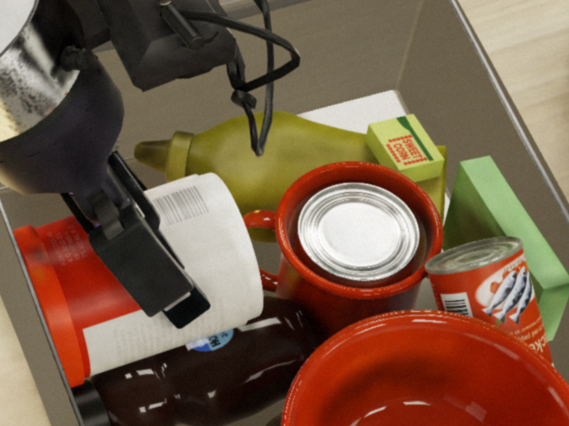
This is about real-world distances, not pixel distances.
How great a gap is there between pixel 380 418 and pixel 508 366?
7.4cm

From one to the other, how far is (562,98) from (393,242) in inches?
8.99

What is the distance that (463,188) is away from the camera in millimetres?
1208

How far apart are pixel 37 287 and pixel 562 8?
0.464 m

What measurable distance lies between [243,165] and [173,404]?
0.543 feet

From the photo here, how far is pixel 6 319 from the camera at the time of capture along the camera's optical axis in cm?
120.0

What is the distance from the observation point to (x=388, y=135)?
1.232 m

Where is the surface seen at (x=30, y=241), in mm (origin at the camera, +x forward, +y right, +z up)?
(1099, -132, -15)

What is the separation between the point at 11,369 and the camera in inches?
46.46

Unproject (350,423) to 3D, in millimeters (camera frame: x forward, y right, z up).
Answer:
(1119, 35, -111)

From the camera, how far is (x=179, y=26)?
96.8cm

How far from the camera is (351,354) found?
43.26 inches

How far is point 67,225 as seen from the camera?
1.111 meters

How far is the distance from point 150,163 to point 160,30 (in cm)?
27.5

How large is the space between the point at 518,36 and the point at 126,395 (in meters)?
0.399

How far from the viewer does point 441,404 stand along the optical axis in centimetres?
113.2

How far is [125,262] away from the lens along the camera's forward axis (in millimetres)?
1026

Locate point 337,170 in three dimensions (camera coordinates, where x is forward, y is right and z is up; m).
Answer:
(1.184, 0.030, 0.024)
